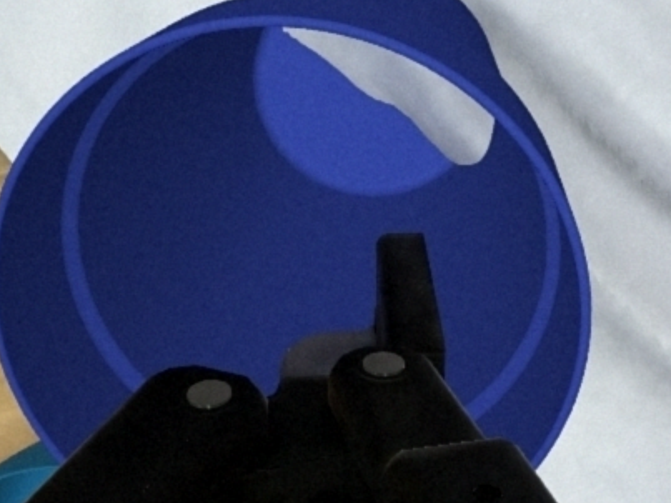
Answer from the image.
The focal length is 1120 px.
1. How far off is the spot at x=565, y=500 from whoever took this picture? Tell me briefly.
344 mm from the camera.
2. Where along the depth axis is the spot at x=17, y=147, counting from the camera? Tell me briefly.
Around 319 mm.
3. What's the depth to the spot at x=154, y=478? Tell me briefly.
Close to 102 mm.
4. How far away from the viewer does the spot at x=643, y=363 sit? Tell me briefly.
About 312 mm from the camera.
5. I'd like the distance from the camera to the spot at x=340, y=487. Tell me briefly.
Looks like 119 mm.
